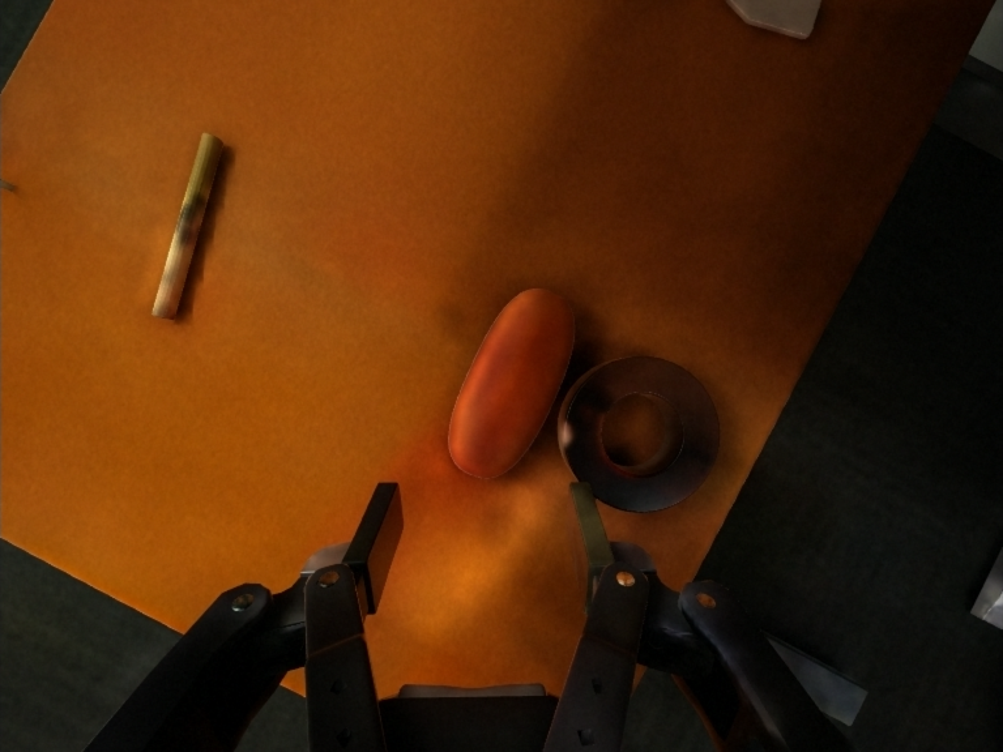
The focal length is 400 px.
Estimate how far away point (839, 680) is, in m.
0.679
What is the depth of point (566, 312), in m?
0.168
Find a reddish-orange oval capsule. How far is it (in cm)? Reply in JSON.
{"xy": [494, 393], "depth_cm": 16.4}
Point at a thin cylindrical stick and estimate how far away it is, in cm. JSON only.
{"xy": [163, 299], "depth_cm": 17.8}
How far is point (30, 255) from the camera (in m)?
0.185
